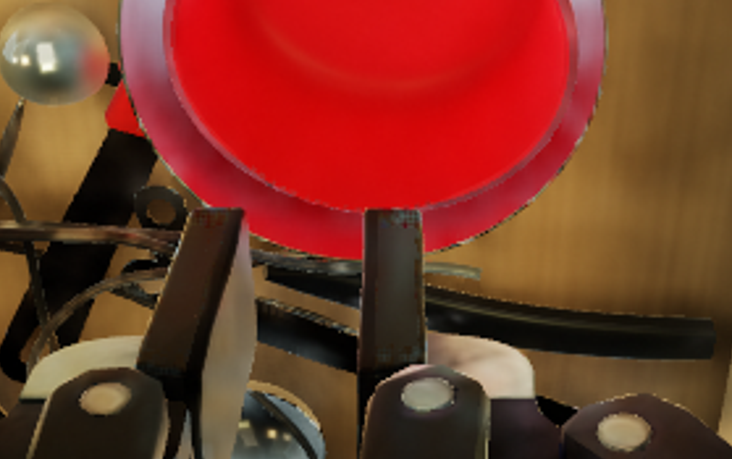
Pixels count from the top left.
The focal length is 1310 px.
In camera coordinates, the large red measuring cup seen at (444, 3) has a depth of 25.7 cm.
The actual distance between the small silver measuring spoon seen at (77, 59) and the large red measuring cup seen at (444, 3) is close to 7.5 cm.
The depth gap between the surface at (541, 79) and the farther surface at (95, 263) is 6.2 cm.
The surface at (665, 19) is at a depth of 26.7 cm.
The small silver measuring spoon seen at (77, 59) has a depth from the camera of 26.9 cm.
